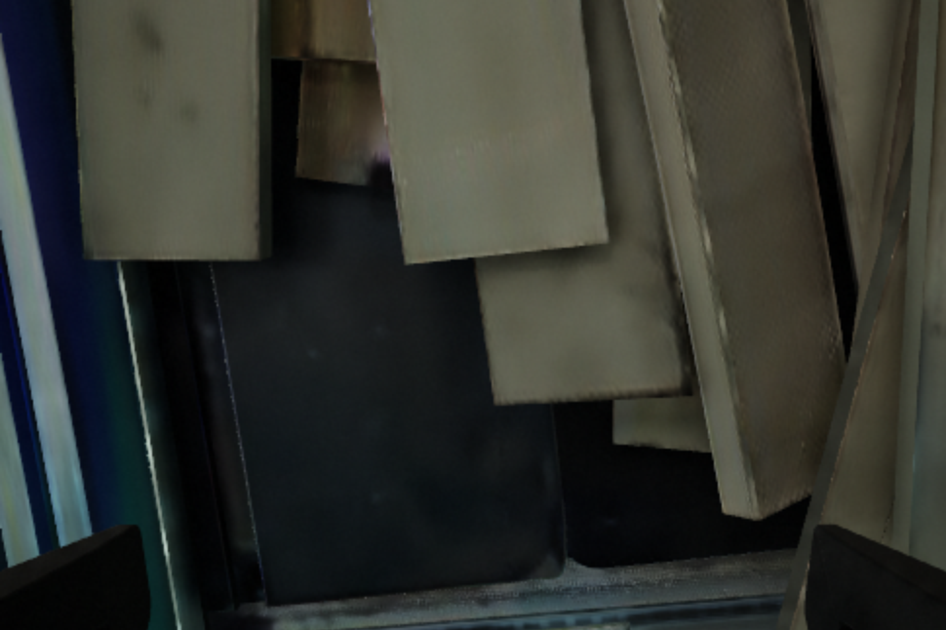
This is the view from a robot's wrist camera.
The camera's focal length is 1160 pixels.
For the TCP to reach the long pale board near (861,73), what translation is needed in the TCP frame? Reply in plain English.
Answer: In the end effector's own frame, reaching the long pale board near (861,73) takes a move of 4.3 in right, 1.0 in up and 8.5 in forward.
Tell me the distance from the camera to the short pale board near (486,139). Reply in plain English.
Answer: Seen from the camera, the short pale board near (486,139) lies at a depth of 13.6 in.
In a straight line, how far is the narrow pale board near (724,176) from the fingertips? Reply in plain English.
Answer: The gap between the jaw tips and the narrow pale board near (724,176) is about 8.7 in.
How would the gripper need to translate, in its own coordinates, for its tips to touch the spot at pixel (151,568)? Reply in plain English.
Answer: The end effector reaches the spot at pixel (151,568) with its fingertips after moving 4.8 in left, 5.8 in down and 8.5 in forward.
